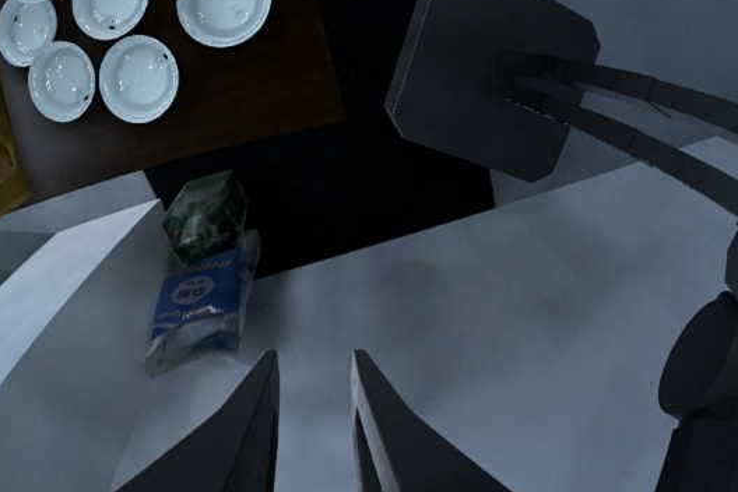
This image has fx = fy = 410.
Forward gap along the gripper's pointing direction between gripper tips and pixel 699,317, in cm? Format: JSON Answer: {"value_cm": 13.0}
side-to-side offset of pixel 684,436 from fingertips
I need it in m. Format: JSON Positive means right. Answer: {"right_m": 0.290}
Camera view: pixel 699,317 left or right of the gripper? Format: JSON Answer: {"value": "right"}
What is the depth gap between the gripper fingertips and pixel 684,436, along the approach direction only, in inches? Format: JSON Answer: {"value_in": 1.2}
